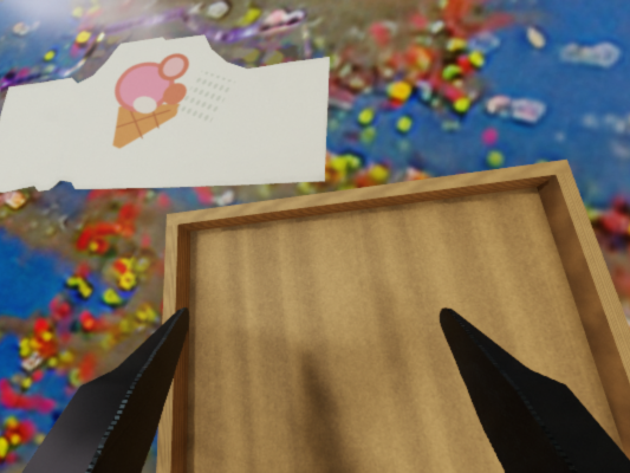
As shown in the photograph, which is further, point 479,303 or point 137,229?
point 137,229

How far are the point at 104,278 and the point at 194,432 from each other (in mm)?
125

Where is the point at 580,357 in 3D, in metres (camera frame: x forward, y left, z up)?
(0.164, -0.138, -0.063)

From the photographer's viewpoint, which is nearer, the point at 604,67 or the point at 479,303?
the point at 479,303

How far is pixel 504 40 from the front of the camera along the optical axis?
0.749 feet

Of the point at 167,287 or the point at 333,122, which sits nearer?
the point at 167,287

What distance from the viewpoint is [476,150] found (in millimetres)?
208

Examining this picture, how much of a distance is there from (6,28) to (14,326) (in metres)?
0.31

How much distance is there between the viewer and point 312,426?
0.17 metres

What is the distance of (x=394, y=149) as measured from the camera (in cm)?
21.3

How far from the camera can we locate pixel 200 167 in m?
0.22

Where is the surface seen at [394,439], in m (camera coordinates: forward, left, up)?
(0.161, -0.041, -0.108)

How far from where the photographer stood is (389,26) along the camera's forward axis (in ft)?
0.79

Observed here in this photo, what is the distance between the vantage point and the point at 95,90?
0.25 m

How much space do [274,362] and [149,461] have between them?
0.324 ft

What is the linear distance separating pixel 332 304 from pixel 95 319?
168 millimetres

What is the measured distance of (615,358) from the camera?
15.1cm

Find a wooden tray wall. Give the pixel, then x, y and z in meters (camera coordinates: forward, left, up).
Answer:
[566,229], at (0.171, -0.136, 0.004)
